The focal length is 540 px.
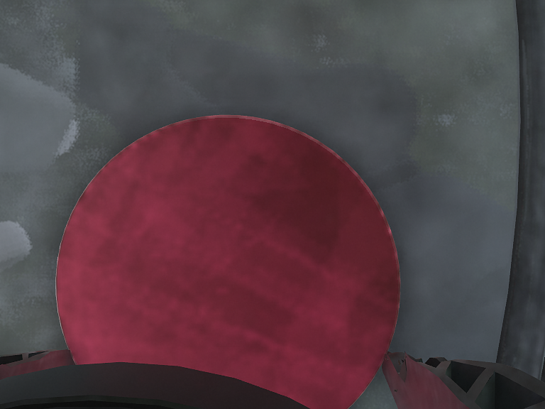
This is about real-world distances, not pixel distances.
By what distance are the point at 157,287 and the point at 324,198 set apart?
0.049 m

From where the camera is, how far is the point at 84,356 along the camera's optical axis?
14.1 cm

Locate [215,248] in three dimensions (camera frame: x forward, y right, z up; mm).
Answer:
(139, -15, -11)

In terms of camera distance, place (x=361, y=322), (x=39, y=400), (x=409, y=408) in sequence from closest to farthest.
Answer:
(x=39, y=400) → (x=409, y=408) → (x=361, y=322)

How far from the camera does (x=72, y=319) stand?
0.140 m

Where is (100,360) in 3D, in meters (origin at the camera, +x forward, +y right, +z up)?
(0.141, -0.045, -0.040)

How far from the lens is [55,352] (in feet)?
0.437

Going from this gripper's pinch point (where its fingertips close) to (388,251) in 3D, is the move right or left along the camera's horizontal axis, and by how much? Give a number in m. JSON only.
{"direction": "right", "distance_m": 0.041}

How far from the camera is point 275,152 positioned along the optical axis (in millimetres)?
137

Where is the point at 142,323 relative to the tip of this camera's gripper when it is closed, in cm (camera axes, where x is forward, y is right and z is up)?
(-0.4, -2.2, 1.0)

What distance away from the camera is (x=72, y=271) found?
0.458 feet

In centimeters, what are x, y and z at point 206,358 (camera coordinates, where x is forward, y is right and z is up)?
(14.1, -1.7, -4.0)

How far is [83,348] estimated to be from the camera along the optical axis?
5.54 inches

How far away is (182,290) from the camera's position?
140 mm

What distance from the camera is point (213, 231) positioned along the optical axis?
0.455 ft

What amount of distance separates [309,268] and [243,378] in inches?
1.32

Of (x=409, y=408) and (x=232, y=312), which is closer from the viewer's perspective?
(x=409, y=408)

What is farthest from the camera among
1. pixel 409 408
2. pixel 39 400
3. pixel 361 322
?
pixel 361 322

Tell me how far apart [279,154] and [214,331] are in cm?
4.8

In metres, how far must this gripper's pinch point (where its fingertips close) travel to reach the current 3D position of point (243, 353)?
0.006

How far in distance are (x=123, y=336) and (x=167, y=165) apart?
4.5cm

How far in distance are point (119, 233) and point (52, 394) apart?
0.103 meters

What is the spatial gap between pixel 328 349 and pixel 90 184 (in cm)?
7.4

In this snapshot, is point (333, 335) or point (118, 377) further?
point (333, 335)

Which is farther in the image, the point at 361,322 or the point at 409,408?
the point at 361,322

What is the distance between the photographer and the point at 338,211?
0.138 meters
